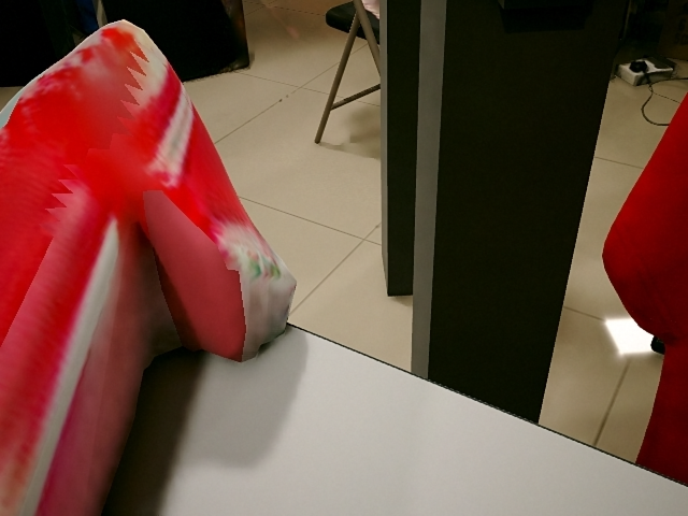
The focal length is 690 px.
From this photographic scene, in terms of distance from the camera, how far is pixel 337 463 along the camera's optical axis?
193 mm

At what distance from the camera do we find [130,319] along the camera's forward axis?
195mm

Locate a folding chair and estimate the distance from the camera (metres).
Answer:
(353, 13), 1.632 metres

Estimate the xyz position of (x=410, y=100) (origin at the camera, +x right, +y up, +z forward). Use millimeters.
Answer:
(107, 256, 1120)

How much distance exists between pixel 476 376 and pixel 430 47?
0.375 metres

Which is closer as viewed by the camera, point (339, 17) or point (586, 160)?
point (586, 160)

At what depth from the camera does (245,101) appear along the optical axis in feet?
6.956

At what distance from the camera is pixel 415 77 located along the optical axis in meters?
1.096

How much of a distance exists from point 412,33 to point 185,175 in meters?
0.924

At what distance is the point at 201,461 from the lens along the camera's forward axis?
0.195 m

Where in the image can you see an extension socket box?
[650,65]

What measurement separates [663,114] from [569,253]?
58.34 inches

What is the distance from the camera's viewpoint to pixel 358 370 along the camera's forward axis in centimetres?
22.0

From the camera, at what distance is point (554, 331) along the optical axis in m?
0.754

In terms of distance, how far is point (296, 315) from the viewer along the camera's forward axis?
1347mm

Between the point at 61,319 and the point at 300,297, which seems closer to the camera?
the point at 61,319

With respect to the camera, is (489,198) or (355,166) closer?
(489,198)

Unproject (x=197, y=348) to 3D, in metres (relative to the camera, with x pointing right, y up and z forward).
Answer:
(-0.048, -0.030, 0.225)

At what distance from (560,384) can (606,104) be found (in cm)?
112.5
